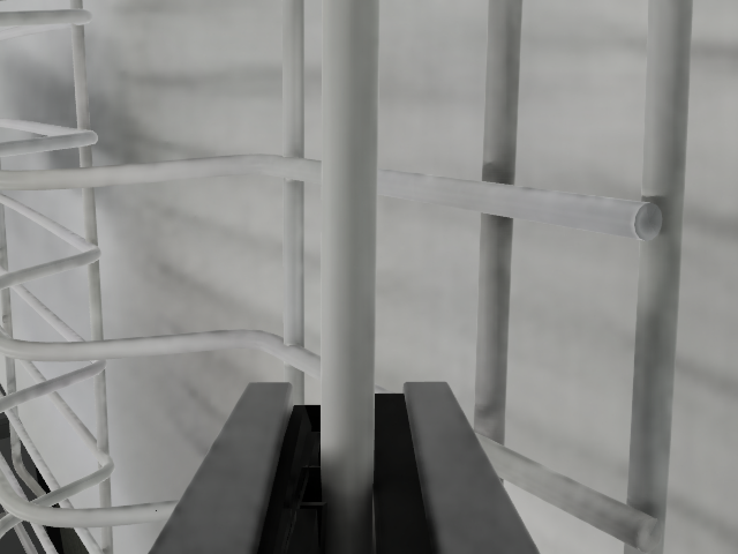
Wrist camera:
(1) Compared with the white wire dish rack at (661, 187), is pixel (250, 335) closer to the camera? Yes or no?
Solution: No.
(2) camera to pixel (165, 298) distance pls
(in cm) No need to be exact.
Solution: 43 cm.
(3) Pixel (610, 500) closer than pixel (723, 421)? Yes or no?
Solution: Yes.
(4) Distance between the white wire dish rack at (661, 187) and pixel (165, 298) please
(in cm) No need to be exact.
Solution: 37 cm.
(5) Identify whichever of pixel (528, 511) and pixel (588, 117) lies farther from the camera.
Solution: Pixel (528, 511).
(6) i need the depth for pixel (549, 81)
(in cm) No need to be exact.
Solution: 18 cm.
